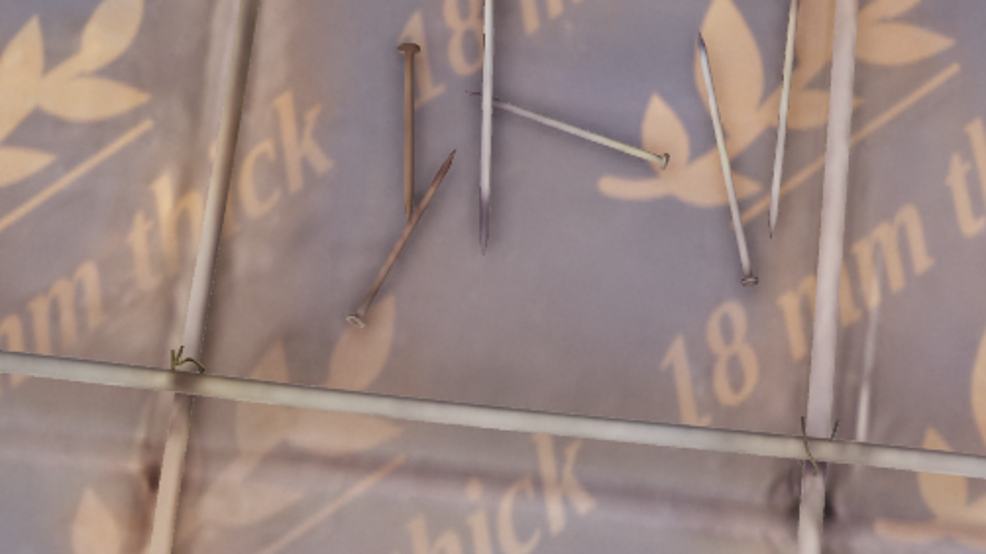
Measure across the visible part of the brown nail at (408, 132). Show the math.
Real size ≈ 7.4 cm
Edges: (408, 43), (408, 219)
Size in pixels = 219 - 43 = 176 px
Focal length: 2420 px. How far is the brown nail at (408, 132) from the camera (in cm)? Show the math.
Depth = focal length * real size / size in pixels = 2420 * 7.4 / 176 = 101.8 cm
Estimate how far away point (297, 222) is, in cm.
98.1
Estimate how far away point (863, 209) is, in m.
0.974
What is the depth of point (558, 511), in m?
0.947
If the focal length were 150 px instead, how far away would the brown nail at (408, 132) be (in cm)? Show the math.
Depth = focal length * real size / size in pixels = 150 * 7.4 / 176 = 6.3 cm
